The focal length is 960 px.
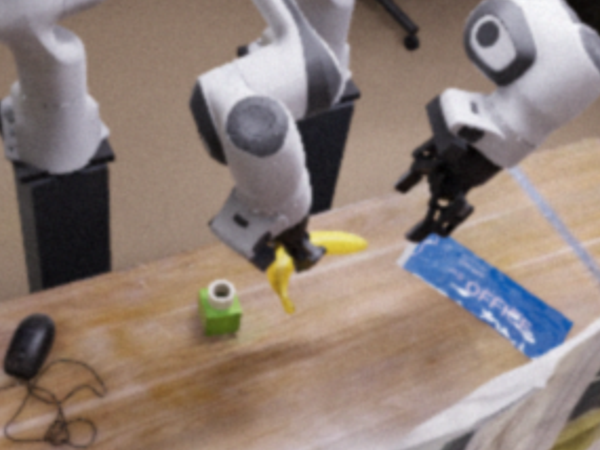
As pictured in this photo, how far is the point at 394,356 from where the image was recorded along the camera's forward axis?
147.9 centimetres

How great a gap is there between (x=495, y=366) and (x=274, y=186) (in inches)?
23.24

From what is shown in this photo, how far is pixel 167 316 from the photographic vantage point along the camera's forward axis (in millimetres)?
1470

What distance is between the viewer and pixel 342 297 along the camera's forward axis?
5.055 ft

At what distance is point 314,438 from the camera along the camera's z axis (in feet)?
4.485

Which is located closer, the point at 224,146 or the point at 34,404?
the point at 224,146

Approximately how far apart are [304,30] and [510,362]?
26.17 inches

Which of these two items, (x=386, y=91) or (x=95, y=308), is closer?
(x=95, y=308)

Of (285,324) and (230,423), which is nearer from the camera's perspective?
(230,423)

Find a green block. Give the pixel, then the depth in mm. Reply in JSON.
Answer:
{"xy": [217, 324], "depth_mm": 1438}

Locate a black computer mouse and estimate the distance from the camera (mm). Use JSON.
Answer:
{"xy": [32, 352], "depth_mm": 1362}

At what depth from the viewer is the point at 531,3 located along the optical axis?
46.82 inches

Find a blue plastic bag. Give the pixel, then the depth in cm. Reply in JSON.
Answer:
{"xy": [478, 280], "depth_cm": 159.3}

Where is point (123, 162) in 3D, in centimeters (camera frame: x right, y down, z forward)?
(-53.6, -18.8, 287.2)

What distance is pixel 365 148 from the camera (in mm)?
3051

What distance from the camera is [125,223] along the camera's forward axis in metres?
2.715

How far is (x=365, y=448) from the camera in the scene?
136.7 centimetres

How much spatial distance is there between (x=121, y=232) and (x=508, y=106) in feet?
5.594

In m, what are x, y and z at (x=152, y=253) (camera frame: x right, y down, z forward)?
(-0.412, 0.080, 2.657)

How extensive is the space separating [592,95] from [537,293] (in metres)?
0.533
